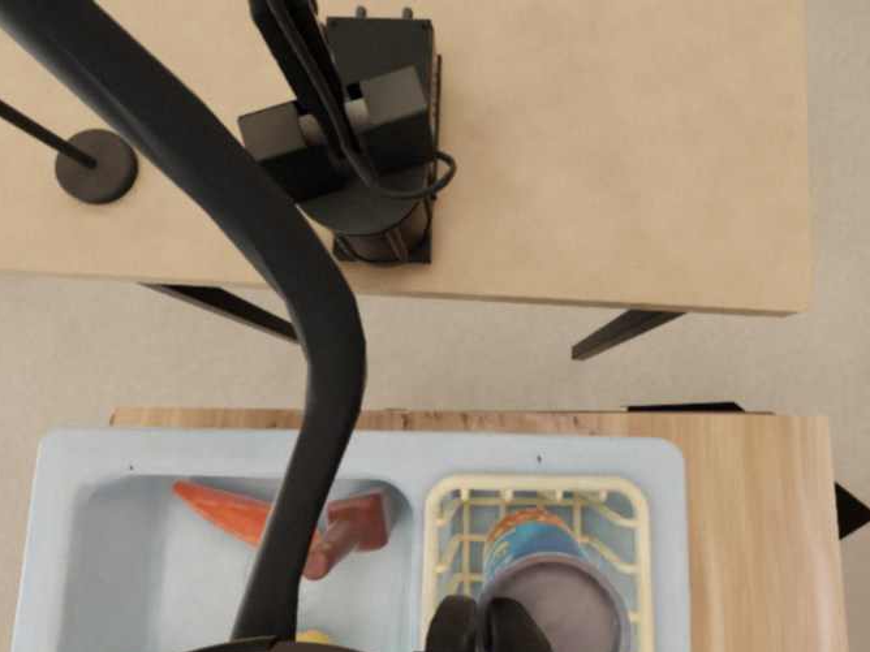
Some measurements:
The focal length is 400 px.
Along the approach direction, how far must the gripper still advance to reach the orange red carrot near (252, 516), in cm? About 8.6 centimeters.
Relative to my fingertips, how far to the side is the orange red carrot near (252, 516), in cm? Left: 15.3 centimeters.
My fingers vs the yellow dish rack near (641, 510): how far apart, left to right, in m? Right: 0.091 meters.
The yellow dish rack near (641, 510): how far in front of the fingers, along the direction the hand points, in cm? About 4.6 centimeters.
